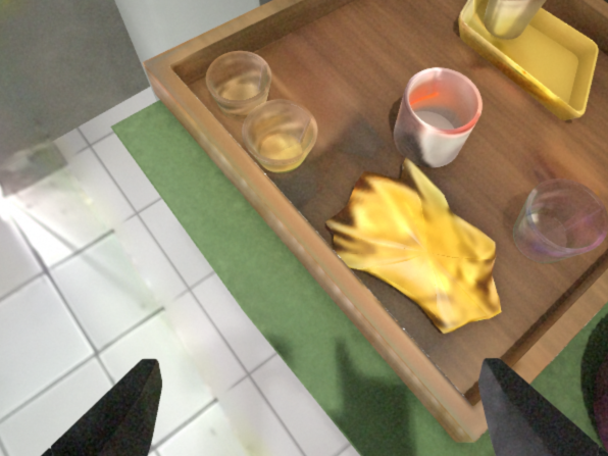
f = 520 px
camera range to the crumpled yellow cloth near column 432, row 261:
16.2 in
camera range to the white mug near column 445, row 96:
18.2 in
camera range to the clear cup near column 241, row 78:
19.4 in
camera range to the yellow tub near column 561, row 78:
19.9 in
